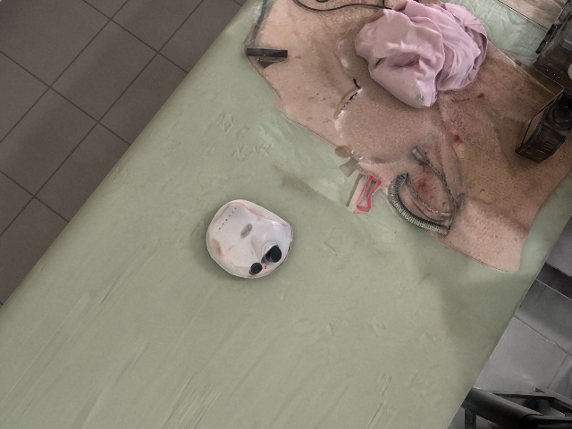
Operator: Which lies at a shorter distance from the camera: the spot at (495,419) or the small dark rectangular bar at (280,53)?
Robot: The small dark rectangular bar at (280,53)
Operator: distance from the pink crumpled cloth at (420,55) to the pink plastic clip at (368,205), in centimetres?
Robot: 28.9 cm
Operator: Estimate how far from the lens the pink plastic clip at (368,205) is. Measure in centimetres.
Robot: 111.8 cm
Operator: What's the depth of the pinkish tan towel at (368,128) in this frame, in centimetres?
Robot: 115.2 cm
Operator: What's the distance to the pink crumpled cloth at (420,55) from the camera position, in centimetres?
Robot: 108.7 cm
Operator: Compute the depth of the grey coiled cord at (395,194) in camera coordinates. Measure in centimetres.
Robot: 110.9 cm
